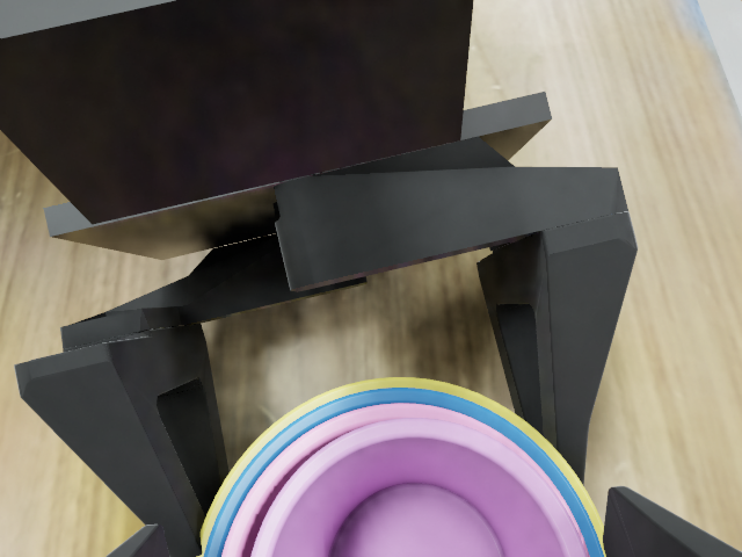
[request] Hey, is the hand aimed at point (164, 434) to within about 0.02 m?
[reply] no
[request] Tell me the sideways offset of point (604, 241) relative to the end effector. Measure in m.
[reply] 0.044 m right
[request] Distance between end-effector fingertips and point (682, 63), in m?
[reply] 0.216 m
[request] Robot, how far forward along the gripper's axis is point (164, 434) from your fingertips, in m?
[reply] 0.022 m
[request] If the hand keeps moving straight where it points, how far until the fingertips are level with point (604, 241), in m?
[reply] 0.026 m
